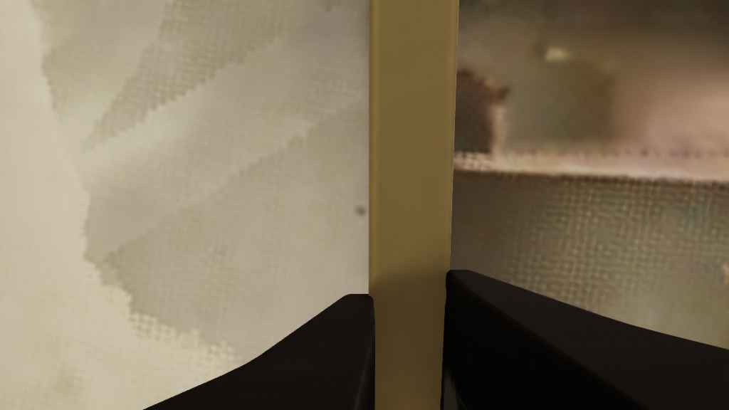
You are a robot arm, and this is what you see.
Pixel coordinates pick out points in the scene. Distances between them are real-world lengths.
Input: What distance is there between the spot at pixel (125, 293) and the spot at pixel (250, 123)? Roughly is fine. Tell me briefly.
Output: That's roughly 4 cm.
Input: Depth reading at the spot at pixel (338, 152)? Roughly is fine. Tell me briefly.
Output: It's 17 cm away.
Input: Are the camera and the spot at pixel (28, 50) separated by more than 8.3 cm?
Output: yes
